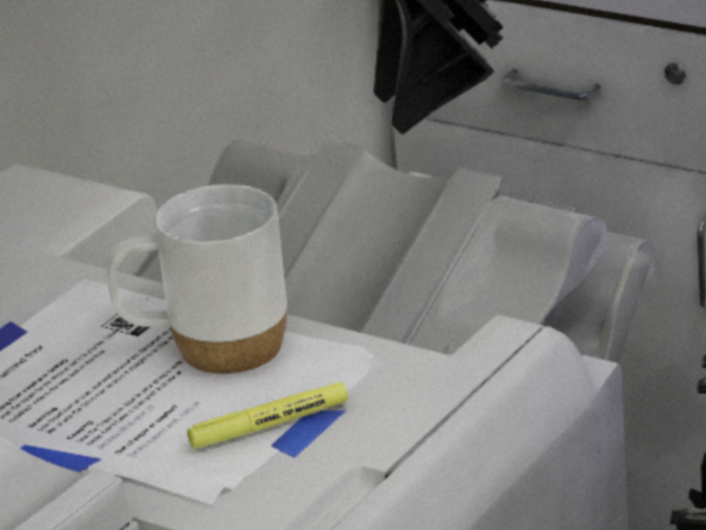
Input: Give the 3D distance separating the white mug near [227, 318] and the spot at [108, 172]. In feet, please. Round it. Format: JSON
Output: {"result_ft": 3}
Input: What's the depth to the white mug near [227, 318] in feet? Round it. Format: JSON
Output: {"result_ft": 7}
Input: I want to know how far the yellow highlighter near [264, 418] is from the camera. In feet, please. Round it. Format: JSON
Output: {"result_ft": 7}
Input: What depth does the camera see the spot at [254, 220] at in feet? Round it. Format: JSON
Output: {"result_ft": 7}
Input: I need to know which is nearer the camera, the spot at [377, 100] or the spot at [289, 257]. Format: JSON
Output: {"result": "spot at [289, 257]"}
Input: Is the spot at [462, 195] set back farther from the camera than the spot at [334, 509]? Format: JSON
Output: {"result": true}
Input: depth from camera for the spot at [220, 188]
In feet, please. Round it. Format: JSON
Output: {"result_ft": 7}
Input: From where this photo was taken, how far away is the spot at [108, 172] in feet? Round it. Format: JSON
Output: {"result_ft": 9}
